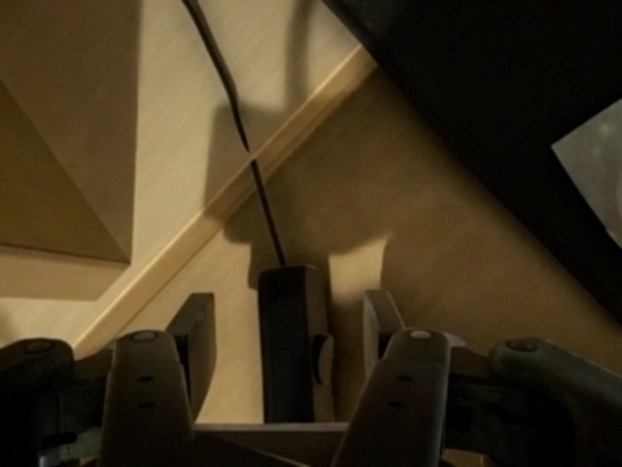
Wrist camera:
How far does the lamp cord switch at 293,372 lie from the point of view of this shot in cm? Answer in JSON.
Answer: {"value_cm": 17}
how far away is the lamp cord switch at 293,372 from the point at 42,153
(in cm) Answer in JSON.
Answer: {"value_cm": 12}
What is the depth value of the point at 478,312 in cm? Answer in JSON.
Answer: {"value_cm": 17}
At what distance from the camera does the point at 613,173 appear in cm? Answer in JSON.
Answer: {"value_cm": 15}
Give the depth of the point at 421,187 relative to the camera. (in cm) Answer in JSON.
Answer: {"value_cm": 18}
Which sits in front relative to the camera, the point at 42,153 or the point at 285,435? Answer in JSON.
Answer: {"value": "point at 285,435"}
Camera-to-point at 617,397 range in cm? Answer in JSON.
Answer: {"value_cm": 9}
